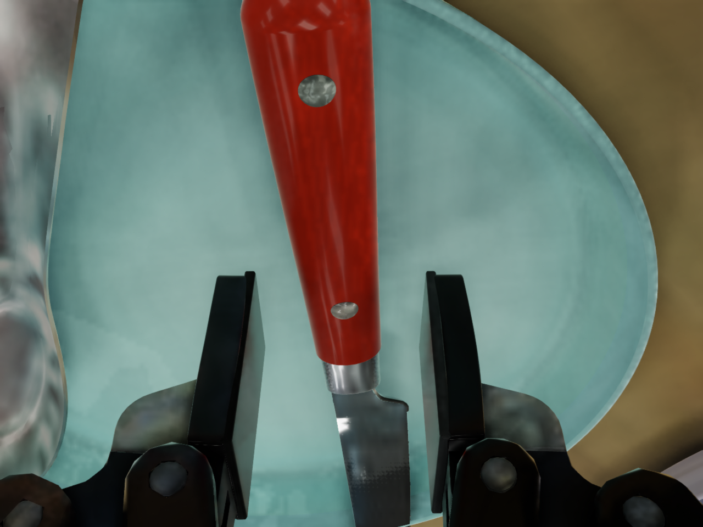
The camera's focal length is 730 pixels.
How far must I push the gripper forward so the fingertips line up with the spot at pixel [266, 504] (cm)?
Ignoring sideways offset, the spot at pixel [266, 504] is ahead of the fingertips along the approach axis by 2.1 cm.
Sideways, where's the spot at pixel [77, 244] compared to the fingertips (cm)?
Seen from the wrist camera, the spot at pixel [77, 244] is offset from the fingertips by 5.8 cm to the left.
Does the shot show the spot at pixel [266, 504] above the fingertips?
No.
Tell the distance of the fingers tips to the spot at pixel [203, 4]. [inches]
The spot at pixel [203, 4] is located 2.4 in from the end effector's fingertips.
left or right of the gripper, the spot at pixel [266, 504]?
With the gripper as reference, the spot at pixel [266, 504] sits to the left.
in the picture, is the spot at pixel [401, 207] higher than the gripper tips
Yes.
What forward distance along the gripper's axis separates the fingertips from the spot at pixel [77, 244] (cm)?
The along-axis distance from the fingertips to the spot at pixel [77, 244] works out to 2.3 cm.
